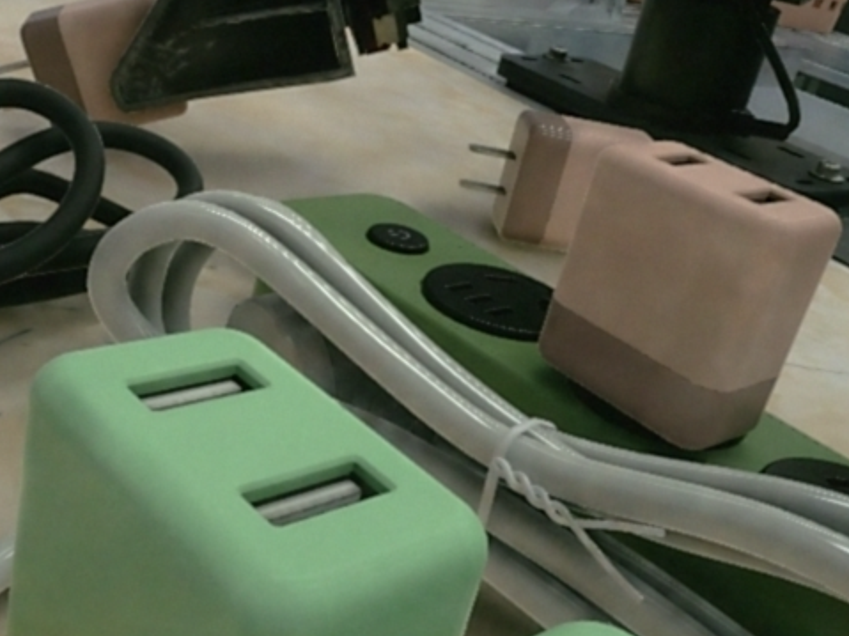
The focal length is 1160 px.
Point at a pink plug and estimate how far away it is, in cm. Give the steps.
Pixel: (718, 312)
Edges: (625, 413), (731, 166)
Size in the image = sqrt((731 - 625)^2 + (413 - 166)^2) = 269 px
Physical size: about 5.0 cm
Distance = focal length * physical size / size in the image = 1160 * 5.0 / 269 = 21.6 cm
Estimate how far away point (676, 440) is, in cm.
21.1
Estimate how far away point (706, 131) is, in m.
0.538
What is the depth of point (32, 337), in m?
0.270
